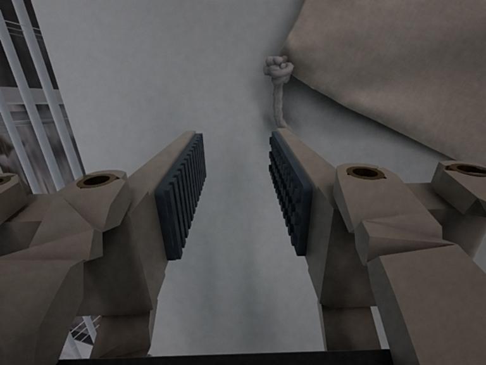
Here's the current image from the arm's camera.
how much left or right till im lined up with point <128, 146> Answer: 0.105 m left
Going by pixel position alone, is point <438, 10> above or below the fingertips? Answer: above
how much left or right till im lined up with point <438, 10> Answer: 0.098 m right
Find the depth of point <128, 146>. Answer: 0.234 m
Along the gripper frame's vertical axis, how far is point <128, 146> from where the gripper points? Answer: 0.033 m down
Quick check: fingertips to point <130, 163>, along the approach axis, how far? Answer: 0.129 m
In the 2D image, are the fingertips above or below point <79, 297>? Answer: above
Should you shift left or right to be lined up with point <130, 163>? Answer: left
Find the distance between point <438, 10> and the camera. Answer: 0.118 m
